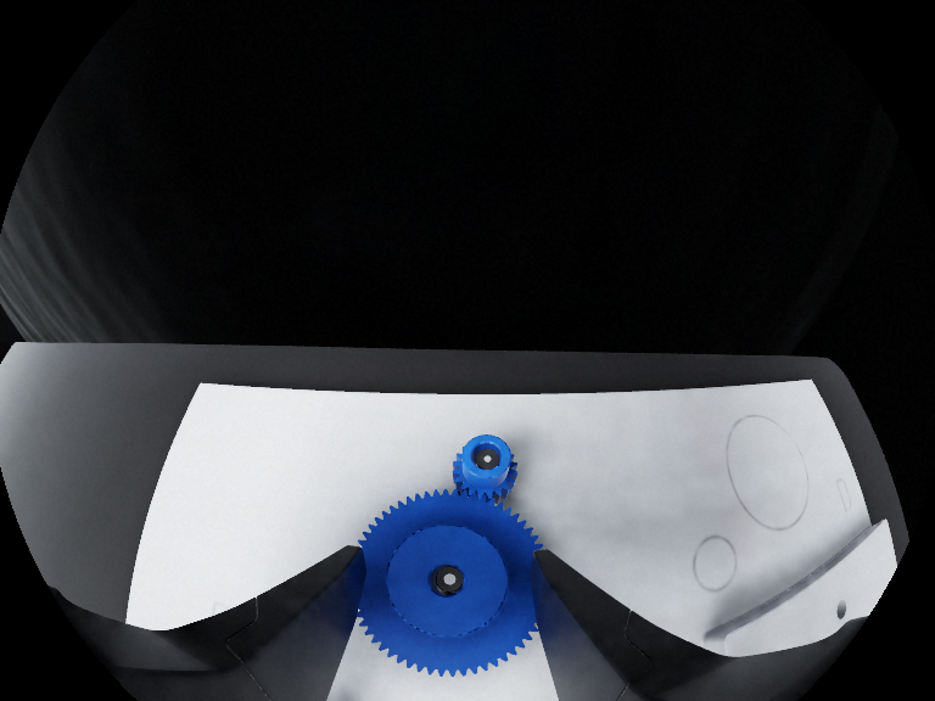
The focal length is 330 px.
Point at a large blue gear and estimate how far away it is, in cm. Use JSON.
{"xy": [407, 613], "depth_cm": 6.7}
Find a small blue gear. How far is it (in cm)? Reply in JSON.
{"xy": [469, 478], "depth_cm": 10.0}
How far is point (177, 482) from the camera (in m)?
0.102
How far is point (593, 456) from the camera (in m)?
0.119
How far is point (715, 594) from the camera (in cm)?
7.4
